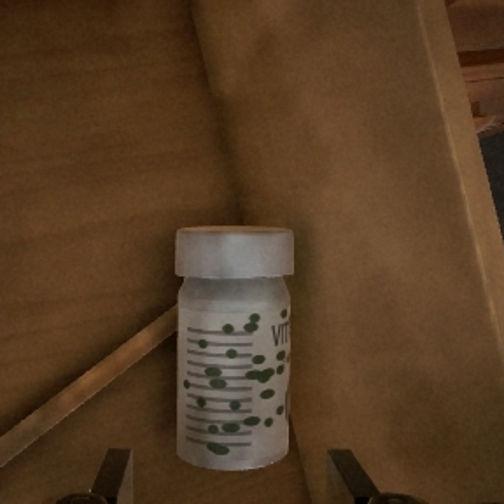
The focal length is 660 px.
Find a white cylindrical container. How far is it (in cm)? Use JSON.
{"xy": [238, 352], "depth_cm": 21.1}
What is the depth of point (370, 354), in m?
0.214
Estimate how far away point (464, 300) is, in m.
0.176
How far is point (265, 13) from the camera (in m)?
0.225
